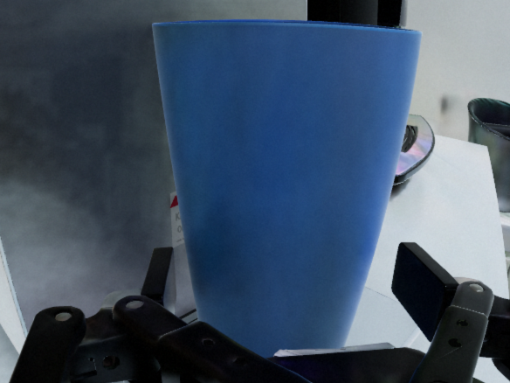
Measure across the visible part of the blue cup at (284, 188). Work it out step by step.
Real span ≈ 6.8 cm
Edge pixels: (175, 188), (391, 188)
Apparent span = 391 - 175 = 216 px
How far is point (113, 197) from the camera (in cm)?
17.5
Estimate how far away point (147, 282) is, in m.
0.13
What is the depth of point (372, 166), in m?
0.11
